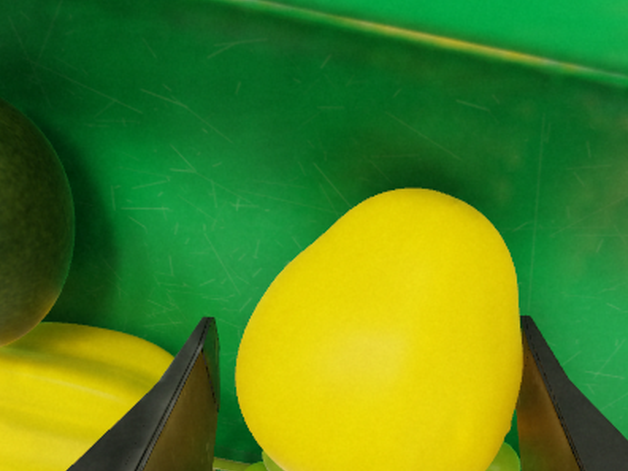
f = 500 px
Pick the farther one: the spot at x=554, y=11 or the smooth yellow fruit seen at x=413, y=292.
I think the smooth yellow fruit seen at x=413, y=292.
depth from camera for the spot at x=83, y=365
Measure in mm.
196 mm.
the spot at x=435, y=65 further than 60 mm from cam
Yep
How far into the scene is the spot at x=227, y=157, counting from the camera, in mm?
The depth is 161 mm.
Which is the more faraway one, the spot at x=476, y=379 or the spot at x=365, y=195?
The spot at x=365, y=195 is further away.
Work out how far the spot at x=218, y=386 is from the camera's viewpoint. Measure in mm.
Estimated at 149 mm.
